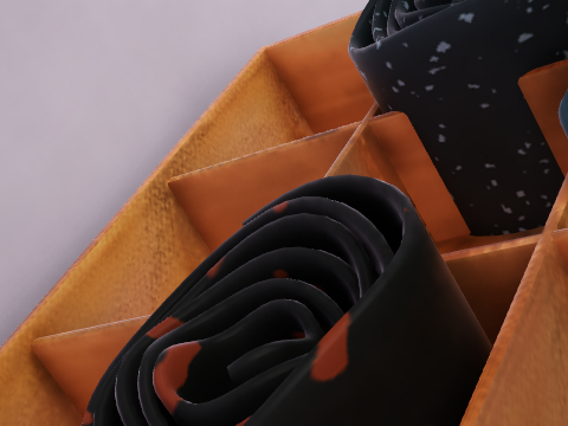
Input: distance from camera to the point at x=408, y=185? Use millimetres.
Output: 367
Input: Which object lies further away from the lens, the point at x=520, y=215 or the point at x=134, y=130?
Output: point at x=134, y=130
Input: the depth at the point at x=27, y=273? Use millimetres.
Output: 379
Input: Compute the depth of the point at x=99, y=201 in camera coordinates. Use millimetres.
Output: 410
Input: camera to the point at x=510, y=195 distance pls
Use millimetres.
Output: 349
